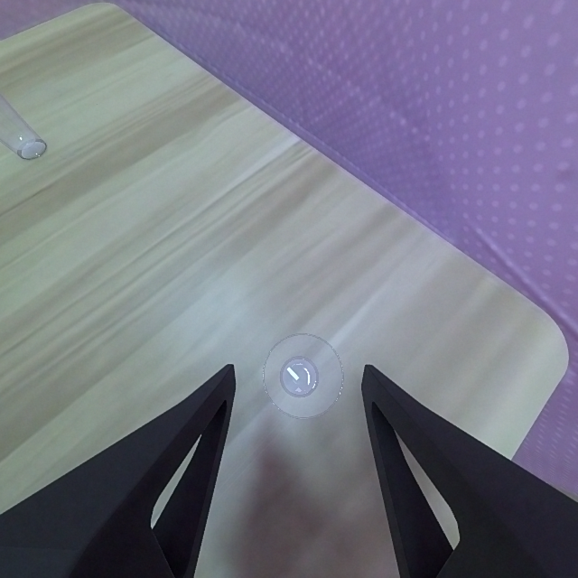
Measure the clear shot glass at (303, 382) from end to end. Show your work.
Actual size ≈ 3.4 cm
Edge pixels: (303, 333), (303, 418)
Apparent size = 418 - 333 = 85 px
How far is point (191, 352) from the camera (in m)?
0.157
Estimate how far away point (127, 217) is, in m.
0.195
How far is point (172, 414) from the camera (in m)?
0.069
